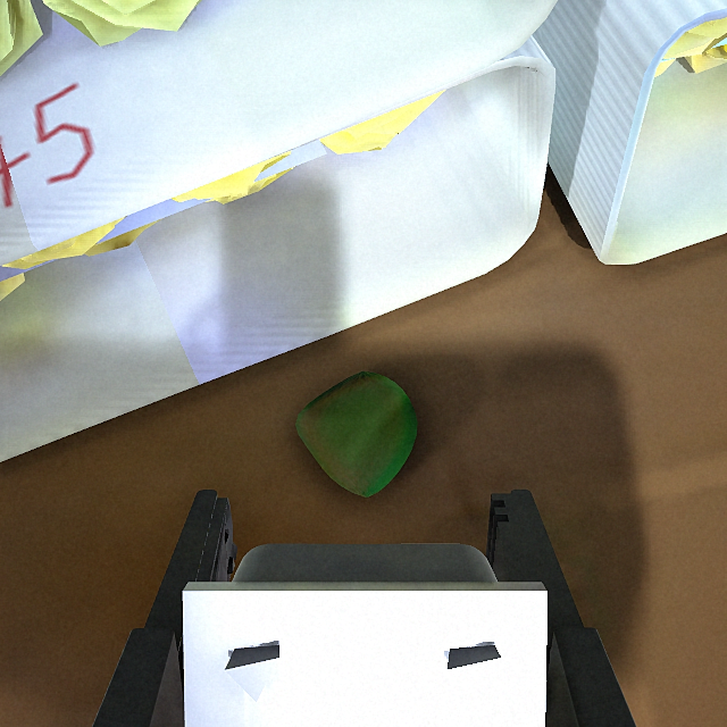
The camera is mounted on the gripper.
- Is the spot at pixel [203, 166] at a shallower depth than the loose leaf @ [359, 412]? Reply YES or NO.
- YES
- For this image, is the spot at pixel [703, 613] less than 9 cm away from the camera? Reply YES or NO.
- NO
- Estimate the distance from the camera to the spot at pixel [174, 164]. Roughly is fine. Reply in plain English.
- The depth at the spot at pixel [174, 164] is 14 cm.
